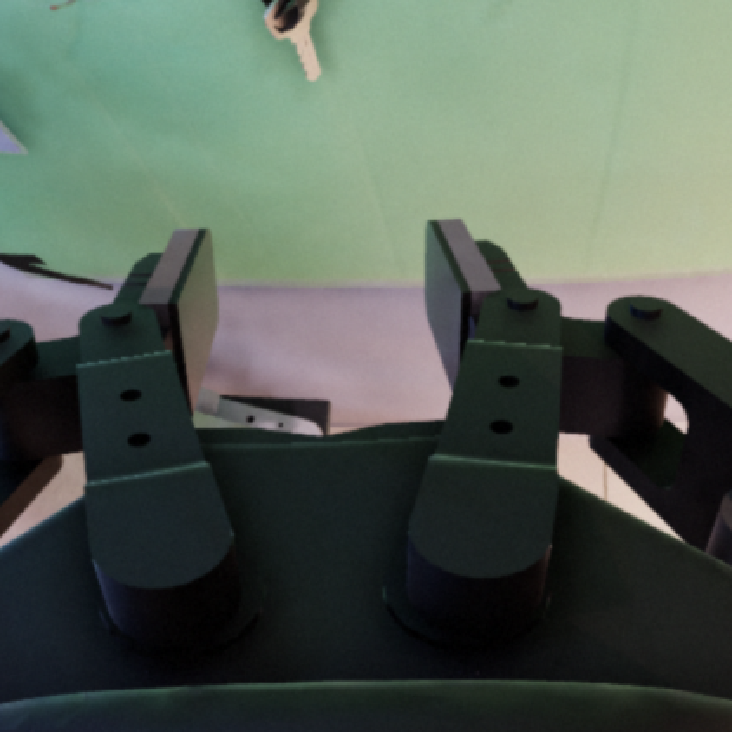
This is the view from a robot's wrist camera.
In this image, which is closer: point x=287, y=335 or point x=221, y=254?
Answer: point x=221, y=254
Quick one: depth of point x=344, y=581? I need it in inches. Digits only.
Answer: 3
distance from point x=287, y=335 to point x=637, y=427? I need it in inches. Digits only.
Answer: 23
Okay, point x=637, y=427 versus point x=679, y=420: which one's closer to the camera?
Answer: point x=637, y=427
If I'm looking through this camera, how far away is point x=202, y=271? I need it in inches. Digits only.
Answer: 6
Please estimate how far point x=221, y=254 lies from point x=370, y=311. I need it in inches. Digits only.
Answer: 6
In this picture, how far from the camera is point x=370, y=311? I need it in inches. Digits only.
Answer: 24
